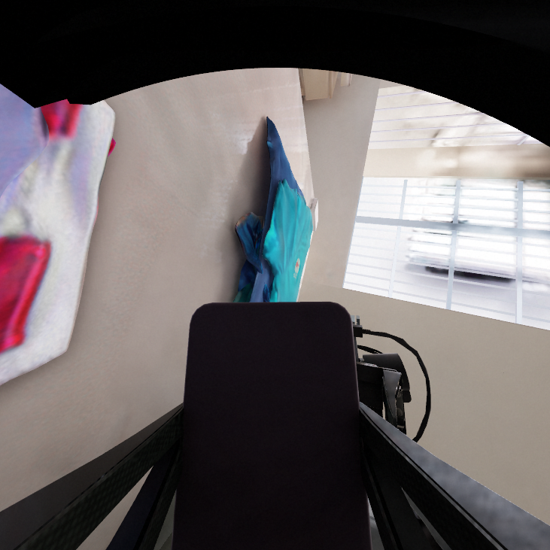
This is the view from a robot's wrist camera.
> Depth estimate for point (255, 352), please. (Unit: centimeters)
Estimated at 7.9 cm.
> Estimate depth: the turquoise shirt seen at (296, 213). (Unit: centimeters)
I'd say 33.4 cm.
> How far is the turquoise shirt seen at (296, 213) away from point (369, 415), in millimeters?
318 mm
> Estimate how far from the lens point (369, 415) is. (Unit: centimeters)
It's 7.1 cm away.
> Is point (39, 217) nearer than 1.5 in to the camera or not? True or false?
False
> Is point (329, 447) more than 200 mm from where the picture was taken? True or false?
False
